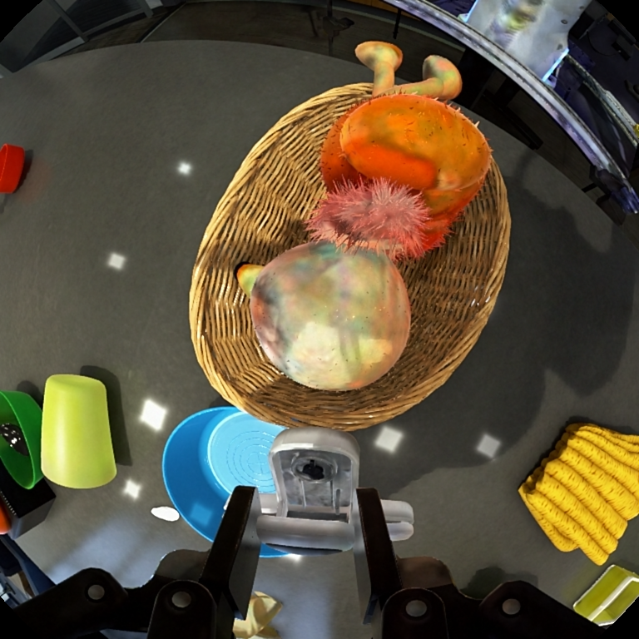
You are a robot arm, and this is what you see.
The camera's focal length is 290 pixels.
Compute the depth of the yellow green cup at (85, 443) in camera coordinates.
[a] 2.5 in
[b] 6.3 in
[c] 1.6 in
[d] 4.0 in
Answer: b
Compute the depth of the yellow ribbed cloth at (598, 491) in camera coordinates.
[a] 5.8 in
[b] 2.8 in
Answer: a
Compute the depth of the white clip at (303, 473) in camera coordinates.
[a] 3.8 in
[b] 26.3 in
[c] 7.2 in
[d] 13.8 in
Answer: a
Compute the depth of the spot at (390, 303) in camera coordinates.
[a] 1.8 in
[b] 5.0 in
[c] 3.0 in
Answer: b
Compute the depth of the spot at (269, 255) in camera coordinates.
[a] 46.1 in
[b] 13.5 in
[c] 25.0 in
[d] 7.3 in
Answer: d
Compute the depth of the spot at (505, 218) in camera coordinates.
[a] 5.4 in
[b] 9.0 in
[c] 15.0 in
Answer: a
